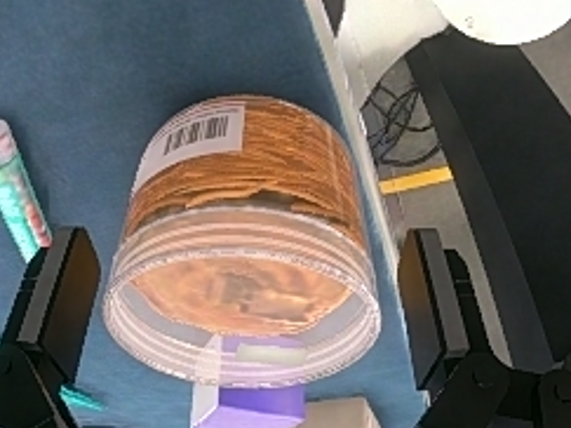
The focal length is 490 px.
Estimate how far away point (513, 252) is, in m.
0.426
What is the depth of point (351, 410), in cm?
33.0
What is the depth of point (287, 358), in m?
0.149
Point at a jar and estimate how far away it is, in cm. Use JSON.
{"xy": [186, 172], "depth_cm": 13.3}
